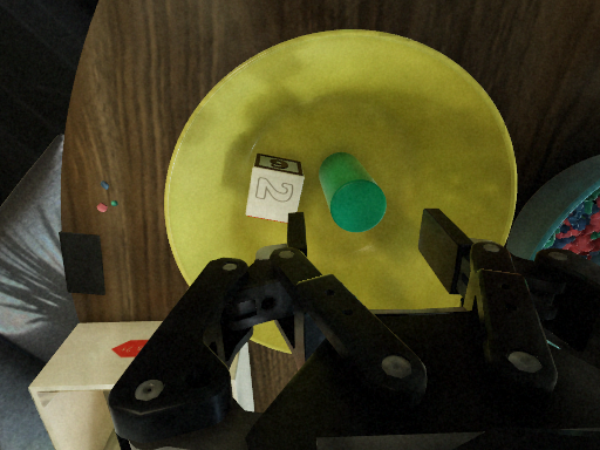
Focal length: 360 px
> Let me know the depth of the white block at pixel (285, 183).
8.1 inches
> Let me know the depth of the blue bowl at pixel (581, 184).
7.6 inches
> Let me know the depth of the green block at pixel (366, 206).
7.2 inches
> Let me know the depth of the surface at (586, 267).
4.4 inches
